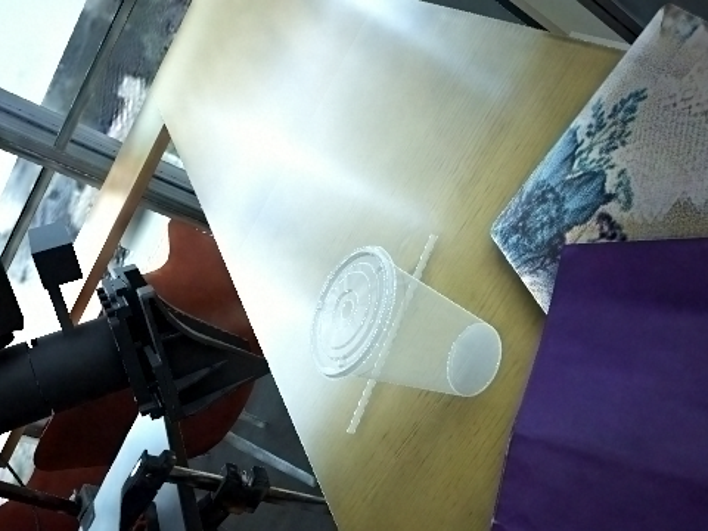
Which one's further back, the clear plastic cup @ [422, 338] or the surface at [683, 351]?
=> the clear plastic cup @ [422, 338]
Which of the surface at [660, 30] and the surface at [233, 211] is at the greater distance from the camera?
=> the surface at [233, 211]
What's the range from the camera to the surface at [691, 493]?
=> 34.8 cm
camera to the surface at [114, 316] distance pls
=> 49.9 cm
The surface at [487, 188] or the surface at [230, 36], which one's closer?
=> the surface at [487, 188]
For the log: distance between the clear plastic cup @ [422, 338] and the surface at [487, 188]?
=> 19.4 cm
